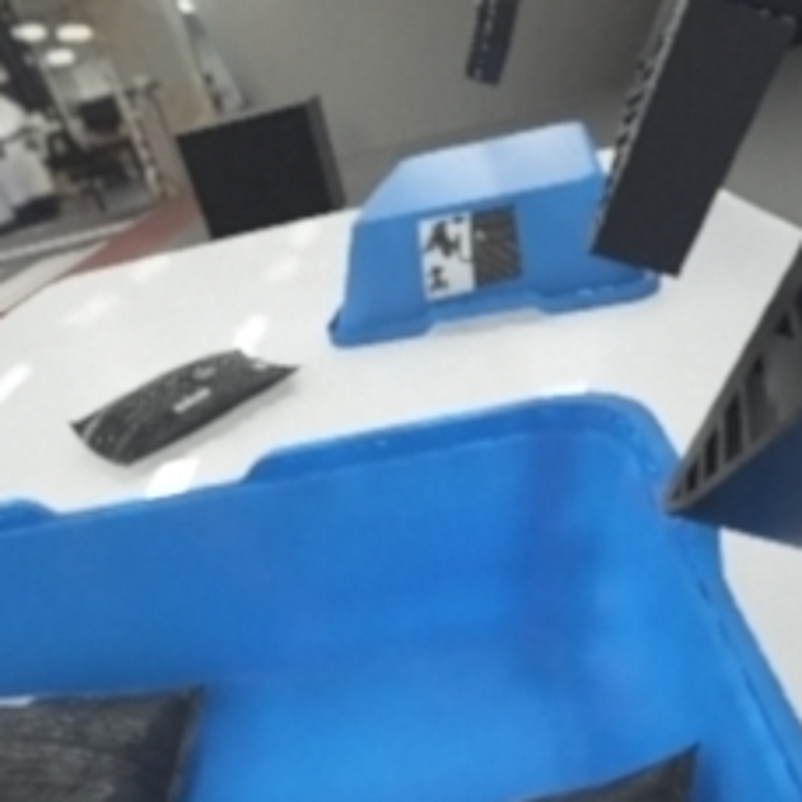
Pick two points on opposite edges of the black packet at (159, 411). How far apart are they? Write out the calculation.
Actual size ≈ 12.3 cm
Edges: (87, 451), (262, 357)
Size in pixels = √((262 − 87)² + (451 − 357)²) = 199 px
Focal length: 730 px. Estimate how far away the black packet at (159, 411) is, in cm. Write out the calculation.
Depth = focal length × actual size / size in pixels = 730 × 12.3 / 199 = 45.1 cm
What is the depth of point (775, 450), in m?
0.070
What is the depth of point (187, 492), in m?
0.237
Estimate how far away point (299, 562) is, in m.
0.235
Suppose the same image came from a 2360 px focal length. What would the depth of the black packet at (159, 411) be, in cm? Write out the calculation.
Depth = focal length × actual size / size in pixels = 2360 × 12.3 / 199 = 145.9 cm
